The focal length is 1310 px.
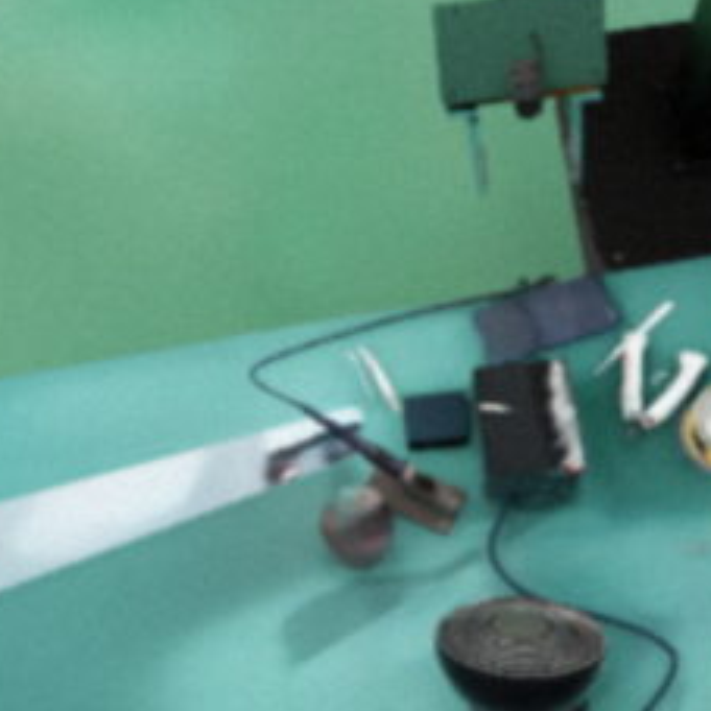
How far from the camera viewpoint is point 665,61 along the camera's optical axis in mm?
2335

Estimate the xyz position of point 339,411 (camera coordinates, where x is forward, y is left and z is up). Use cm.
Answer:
(165.5, 2.1, -7.2)

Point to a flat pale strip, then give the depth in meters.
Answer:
(198,483), 1.622 meters

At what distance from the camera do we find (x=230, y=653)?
153.2 cm

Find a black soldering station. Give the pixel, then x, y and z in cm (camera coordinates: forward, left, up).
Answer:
(508, 443), at (152.9, -17.6, -10.3)

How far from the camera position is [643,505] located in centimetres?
158.8

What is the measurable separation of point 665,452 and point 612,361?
0.440 feet

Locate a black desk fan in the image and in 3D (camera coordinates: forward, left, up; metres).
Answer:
[515, 656], at (1.402, -0.171, -0.324)

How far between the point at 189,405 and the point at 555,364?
0.463m

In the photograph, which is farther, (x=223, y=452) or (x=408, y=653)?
(x=223, y=452)

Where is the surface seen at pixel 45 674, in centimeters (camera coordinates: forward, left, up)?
(153.0, 37.3, -38.5)

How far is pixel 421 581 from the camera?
156.0 centimetres

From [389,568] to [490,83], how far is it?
608 mm

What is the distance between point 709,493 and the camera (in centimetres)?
159.1

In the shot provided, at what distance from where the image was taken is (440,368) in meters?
1.678

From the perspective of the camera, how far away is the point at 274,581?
61.72 inches

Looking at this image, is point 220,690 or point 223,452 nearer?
point 220,690

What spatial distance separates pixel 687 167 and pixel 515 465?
0.907m

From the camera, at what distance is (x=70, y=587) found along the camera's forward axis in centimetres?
157.5
